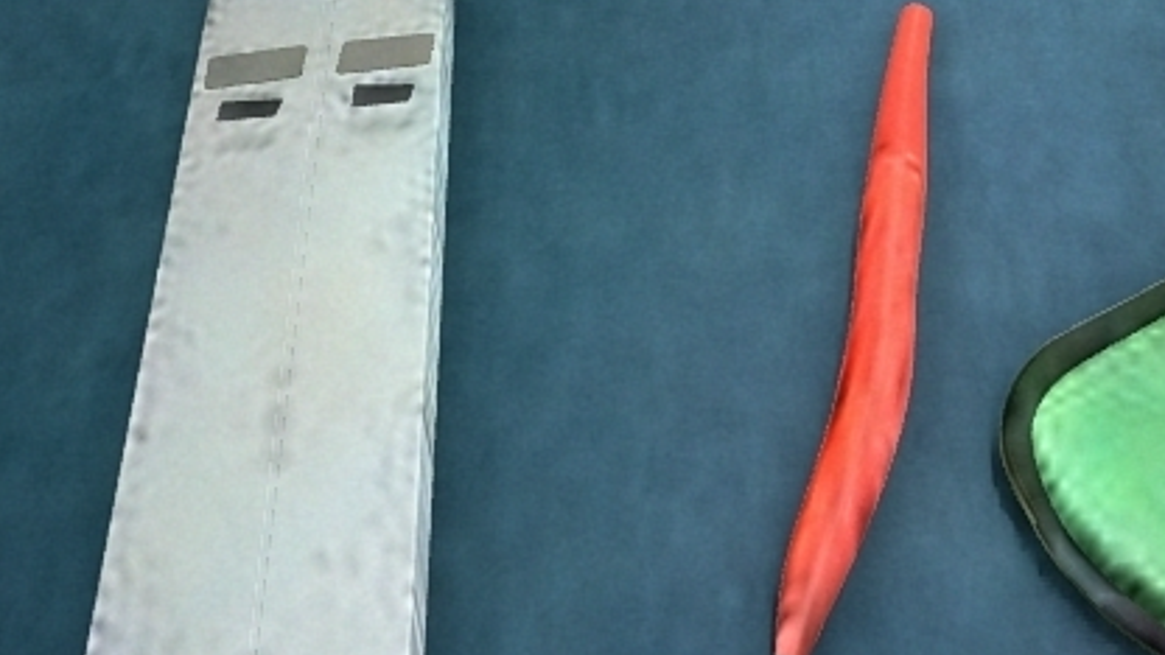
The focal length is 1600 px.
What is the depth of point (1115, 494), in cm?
31.0
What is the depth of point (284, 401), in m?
0.324
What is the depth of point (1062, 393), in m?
0.326
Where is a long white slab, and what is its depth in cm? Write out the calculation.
Location: (320, 247)
Edge pixels: (148, 315), (439, 328)
Span in pixels = √((439 - 148)² + (328 - 315)²) = 291 px
Physical span ≈ 6.2 cm
Depth = focal length · physical span / span in pixels = 1600 · 6.2 / 291 = 34.1 cm
